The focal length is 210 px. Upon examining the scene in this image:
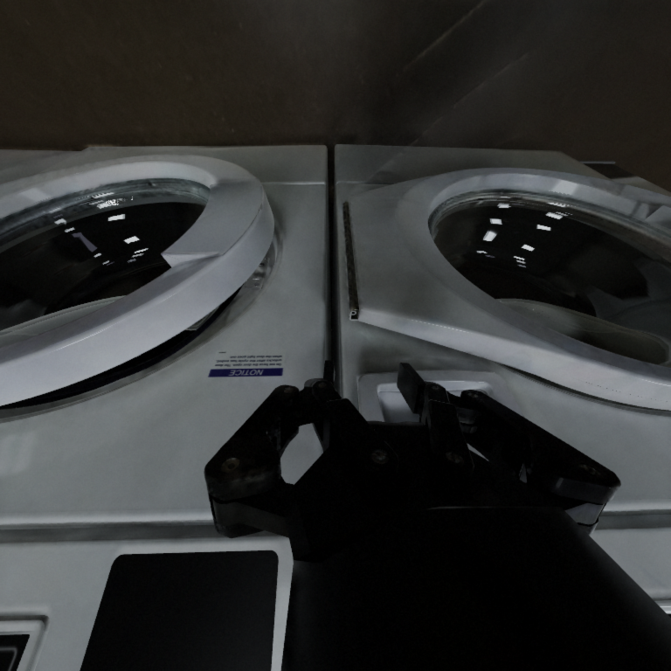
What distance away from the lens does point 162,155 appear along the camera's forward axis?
0.388 meters

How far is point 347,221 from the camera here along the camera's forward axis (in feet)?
1.090

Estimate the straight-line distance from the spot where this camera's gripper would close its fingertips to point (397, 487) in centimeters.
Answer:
10.7

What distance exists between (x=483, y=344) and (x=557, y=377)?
0.076 m

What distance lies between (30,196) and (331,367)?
614mm

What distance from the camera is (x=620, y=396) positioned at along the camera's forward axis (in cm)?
19.2

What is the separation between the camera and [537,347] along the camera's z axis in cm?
18.8

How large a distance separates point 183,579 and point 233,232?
286 mm

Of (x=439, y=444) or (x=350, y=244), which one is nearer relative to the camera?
(x=439, y=444)

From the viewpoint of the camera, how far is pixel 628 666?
0.022m

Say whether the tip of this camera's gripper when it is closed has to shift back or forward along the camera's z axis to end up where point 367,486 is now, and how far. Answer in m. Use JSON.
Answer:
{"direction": "back", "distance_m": 0.105}

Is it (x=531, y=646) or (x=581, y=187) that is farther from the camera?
(x=581, y=187)

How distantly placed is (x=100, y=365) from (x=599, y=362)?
1.425 ft

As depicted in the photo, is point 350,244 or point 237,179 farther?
point 237,179

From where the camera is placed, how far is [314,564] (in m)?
0.042

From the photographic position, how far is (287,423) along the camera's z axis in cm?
11.2

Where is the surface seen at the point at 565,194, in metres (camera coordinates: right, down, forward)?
(0.450, -0.276, 0.406)

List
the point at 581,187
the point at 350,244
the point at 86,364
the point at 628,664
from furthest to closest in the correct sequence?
the point at 581,187, the point at 350,244, the point at 86,364, the point at 628,664

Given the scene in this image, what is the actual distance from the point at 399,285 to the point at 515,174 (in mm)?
420

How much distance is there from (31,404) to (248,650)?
35.0cm

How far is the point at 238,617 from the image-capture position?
0.127 meters

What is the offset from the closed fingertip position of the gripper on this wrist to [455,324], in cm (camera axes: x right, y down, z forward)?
(9.3, -3.9, 3.2)

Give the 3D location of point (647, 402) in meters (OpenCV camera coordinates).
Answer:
(0.286, 0.061, 0.190)

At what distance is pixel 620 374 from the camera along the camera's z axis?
17.7cm

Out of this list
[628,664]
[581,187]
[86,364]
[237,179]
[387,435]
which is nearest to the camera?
[628,664]

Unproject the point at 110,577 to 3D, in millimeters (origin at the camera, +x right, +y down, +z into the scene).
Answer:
(-144, 155, 133)

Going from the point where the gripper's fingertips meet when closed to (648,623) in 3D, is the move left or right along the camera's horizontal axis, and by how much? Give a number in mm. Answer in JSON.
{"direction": "right", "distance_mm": 16}
